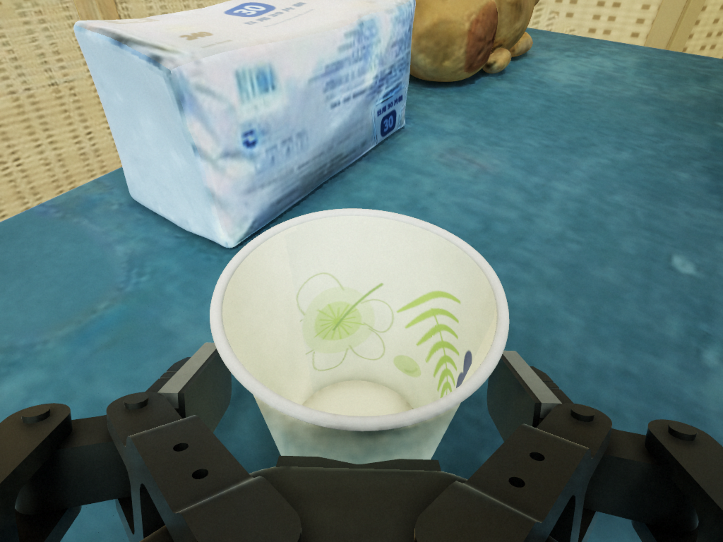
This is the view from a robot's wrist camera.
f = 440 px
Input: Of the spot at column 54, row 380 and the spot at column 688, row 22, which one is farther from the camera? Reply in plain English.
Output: It would be the spot at column 688, row 22.
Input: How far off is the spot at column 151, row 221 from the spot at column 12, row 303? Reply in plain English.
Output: Roughly 8.2 centimetres.
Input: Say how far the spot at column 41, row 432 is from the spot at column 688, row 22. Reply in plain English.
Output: Around 88.5 centimetres.
